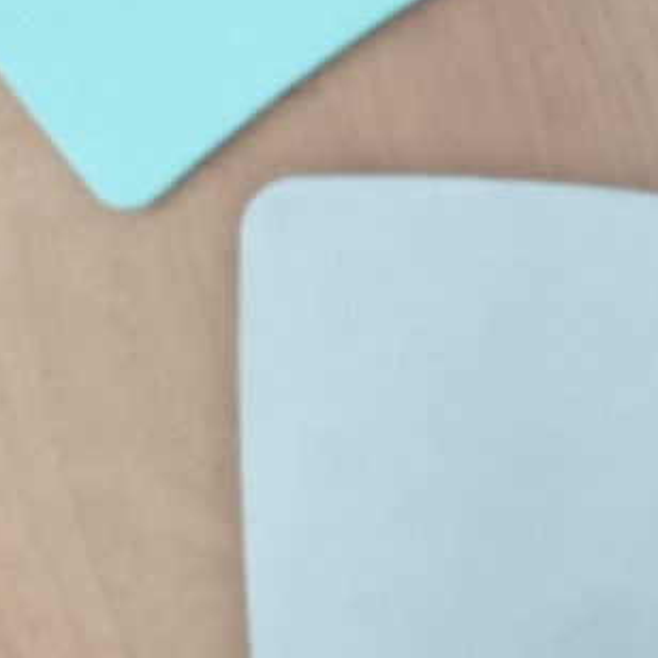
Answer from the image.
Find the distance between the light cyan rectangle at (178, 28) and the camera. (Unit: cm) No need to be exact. Roughly 8 cm.
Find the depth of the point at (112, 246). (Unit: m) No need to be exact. Roughly 0.08 m.
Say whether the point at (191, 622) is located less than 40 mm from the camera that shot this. No.
